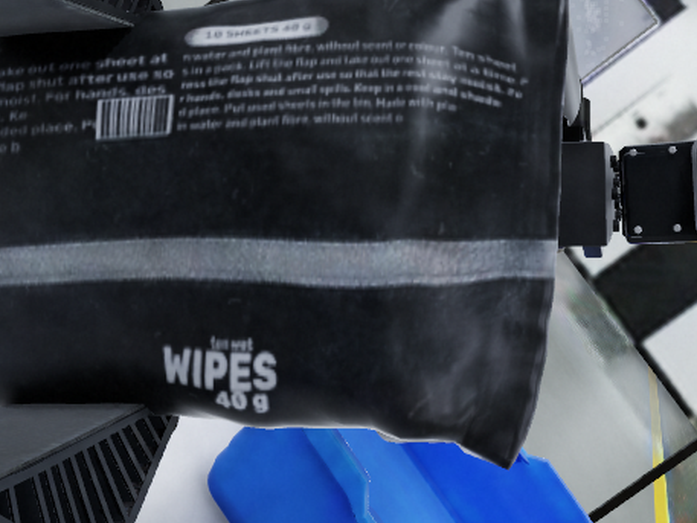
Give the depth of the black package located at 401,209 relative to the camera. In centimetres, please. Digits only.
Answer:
16.2
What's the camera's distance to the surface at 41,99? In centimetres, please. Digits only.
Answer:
17.6
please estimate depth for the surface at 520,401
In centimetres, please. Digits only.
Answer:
17.0
